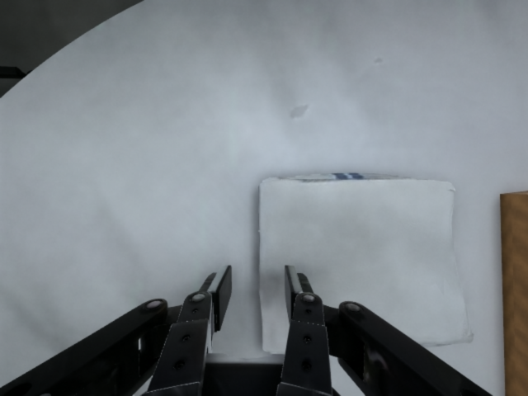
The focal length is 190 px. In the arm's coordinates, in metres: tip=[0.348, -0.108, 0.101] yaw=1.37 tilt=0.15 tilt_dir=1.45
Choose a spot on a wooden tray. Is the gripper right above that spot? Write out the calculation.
Wooden tray: pixel (503, 202)
Spot straight below the gripper: (254, 266)
Offset right in the image ≈ 0.250 m
Offset up in the image ≈ 0.052 m
Image right, in the arm's axes = (cos(yaw), sin(yaw)) = (cos(1.37), sin(1.37)) = (0.199, 0.980)
Image up, in the arm's axes = (-sin(yaw), cos(yaw)) = (-0.980, 0.199)
Move = offset right × image right + offset up × image up = 0.250 × (0.199, 0.980) + 0.052 × (-0.980, 0.199) = (-0.001, 0.255) m
Target = tip + move = (0.348, -0.108) + (-0.001, 0.255) = (0.347, 0.147) m
Length of the move = √((-0.001)² + 0.255²) = 0.255 m
Lined up (within 0.02 m)? 0.255 ≥ 0.02, so no
